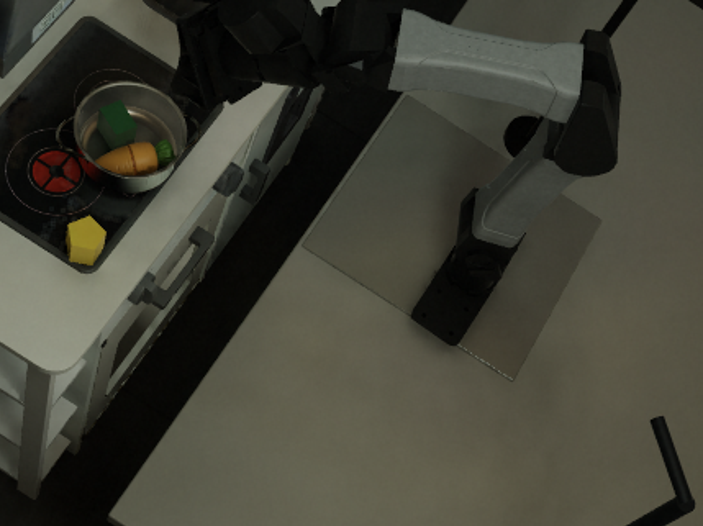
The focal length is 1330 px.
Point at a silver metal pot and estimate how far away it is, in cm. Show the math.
Position in the image: (145, 104)
Edges: (86, 96), (170, 173)
Span in the image = sqrt((170 - 86)^2 + (173 - 96)^2) = 114 px
Real span: about 12.2 cm
Distance = focal length * real span / span in the image = 1330 * 12.2 / 114 = 142.3 cm
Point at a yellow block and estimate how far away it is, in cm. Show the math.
Position in the image: (86, 231)
Edges: (80, 263), (89, 216)
Span in the image = sqrt((89 - 80)^2 + (263 - 216)^2) = 48 px
Real span: about 5.3 cm
Distance = focal length * real span / span in the image = 1330 * 5.3 / 48 = 146.9 cm
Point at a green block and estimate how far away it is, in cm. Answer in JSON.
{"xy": [115, 118], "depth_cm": 146.3}
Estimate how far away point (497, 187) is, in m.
1.487
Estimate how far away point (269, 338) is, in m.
1.591
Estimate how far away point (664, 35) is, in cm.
195.0
